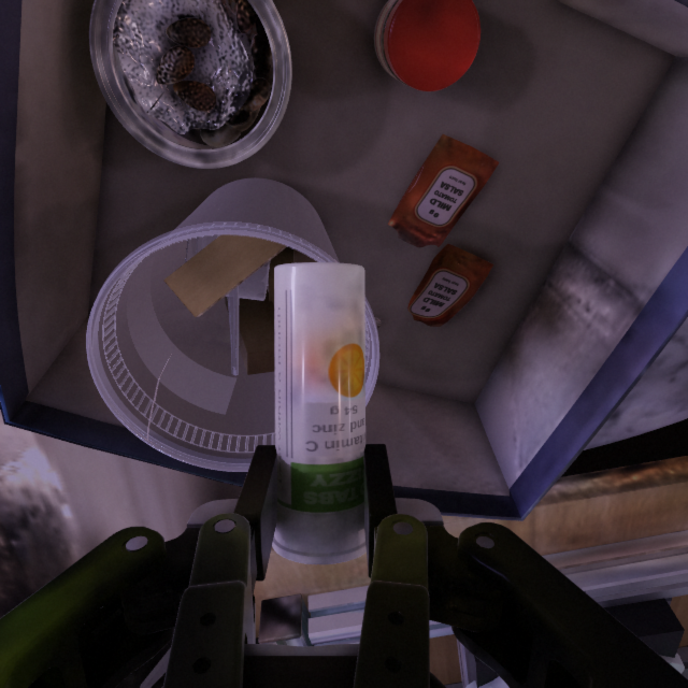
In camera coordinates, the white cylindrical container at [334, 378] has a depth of 14.8 centimeters.
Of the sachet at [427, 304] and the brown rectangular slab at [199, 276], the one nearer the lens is the brown rectangular slab.
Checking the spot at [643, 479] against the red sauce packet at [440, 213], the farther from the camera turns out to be the spot at [643, 479].
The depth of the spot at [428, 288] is 35.7 centimeters.
